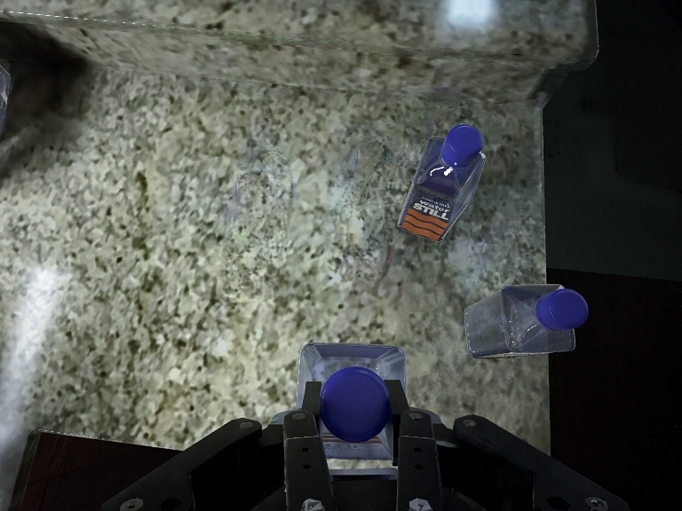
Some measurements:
Query: Can you estimate how far the water bottle at (489,331) is from pixel (517,121)?
Result: about 31.4 centimeters
Query: what is distance of the water bottle at (489,331) to the camera
Result: about 42.3 centimeters
Query: Pixel (463,303): more than 98 centimeters from the lens or not?
Result: no
Query: Measure the straight-line distance from pixel (463,303) to pixel (119,165).
Result: about 46.8 centimeters
Query: So how far away from us is pixel (493,365) in this picture?
Result: about 50.1 centimeters
Query: Find the distance between pixel (119,165) and the camera.
Result: about 56.7 centimeters
